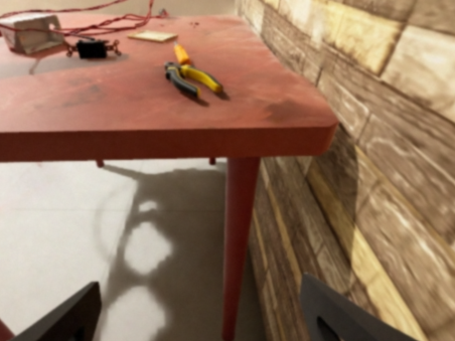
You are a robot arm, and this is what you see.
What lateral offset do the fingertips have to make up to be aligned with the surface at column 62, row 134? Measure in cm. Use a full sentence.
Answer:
The sideways correction needed to align the end effector with the surface at column 62, row 134 is 15.2 cm to the left.
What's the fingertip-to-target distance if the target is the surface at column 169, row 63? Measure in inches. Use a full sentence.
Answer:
Right now, the surface at column 169, row 63 is 15.3 in from the gripper tips.
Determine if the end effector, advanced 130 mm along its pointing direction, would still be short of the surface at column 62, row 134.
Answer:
yes
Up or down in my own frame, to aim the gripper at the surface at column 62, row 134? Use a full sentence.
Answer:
In the end effector's frame, the vertical direction toward the surface at column 62, row 134 is up.
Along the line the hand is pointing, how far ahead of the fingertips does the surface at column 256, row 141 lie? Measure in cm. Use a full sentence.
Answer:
Looking down the gripper's axis, the fingertips are behind the surface at column 256, row 141 by 19.0 cm.
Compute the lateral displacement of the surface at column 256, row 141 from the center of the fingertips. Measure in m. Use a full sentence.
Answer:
Seen from the wrist camera, the surface at column 256, row 141 is offset from the fingertips by 0.067 m to the right.
